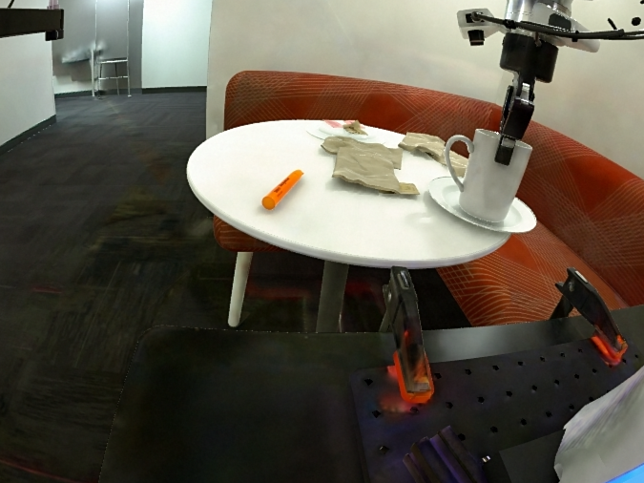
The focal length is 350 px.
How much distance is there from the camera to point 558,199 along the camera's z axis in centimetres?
110.6

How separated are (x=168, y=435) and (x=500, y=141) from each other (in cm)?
48.0

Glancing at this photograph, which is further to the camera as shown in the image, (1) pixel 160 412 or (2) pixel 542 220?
(2) pixel 542 220

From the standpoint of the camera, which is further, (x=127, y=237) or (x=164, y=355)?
(x=127, y=237)

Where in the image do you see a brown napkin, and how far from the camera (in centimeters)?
(372,171), 60.0 centimeters

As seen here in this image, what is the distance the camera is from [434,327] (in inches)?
52.51

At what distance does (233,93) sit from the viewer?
4.143 feet

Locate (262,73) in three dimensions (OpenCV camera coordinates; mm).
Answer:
(-238, -658, 1265)

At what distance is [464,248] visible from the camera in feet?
1.396

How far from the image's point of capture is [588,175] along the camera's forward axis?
962 mm

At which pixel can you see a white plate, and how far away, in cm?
(320, 133), 75.3 cm

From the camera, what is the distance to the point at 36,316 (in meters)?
1.080

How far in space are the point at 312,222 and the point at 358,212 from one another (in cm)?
7.3

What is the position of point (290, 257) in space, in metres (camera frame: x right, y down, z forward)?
(-0.147, 0.074, 1.646)

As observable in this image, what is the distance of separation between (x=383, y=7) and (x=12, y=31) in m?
1.622

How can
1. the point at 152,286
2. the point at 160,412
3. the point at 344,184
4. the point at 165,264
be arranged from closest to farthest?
the point at 160,412 < the point at 344,184 < the point at 152,286 < the point at 165,264

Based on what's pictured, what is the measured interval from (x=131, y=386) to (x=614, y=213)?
49.93 inches

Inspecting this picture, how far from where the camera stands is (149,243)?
159.8cm

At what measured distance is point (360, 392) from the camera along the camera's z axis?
21.3 centimetres

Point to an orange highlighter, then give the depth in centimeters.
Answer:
[288, 180], 49.0 centimeters

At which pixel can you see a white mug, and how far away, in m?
(488, 197), 0.463 m
